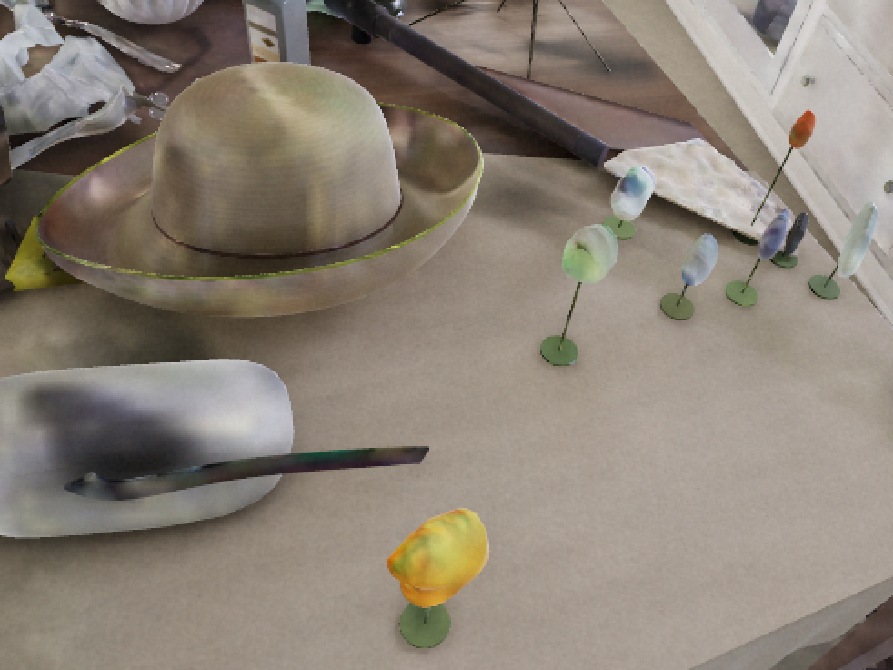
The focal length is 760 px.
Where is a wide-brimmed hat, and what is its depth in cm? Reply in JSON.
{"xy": [210, 186], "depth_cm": 51.3}
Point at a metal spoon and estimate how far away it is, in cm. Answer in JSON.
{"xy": [44, 4], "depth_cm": 75.5}
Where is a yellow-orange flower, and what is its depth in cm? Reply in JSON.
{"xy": [433, 567], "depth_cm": 37.0}
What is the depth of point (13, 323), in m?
0.548
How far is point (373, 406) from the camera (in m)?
0.564
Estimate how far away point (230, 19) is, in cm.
81.1
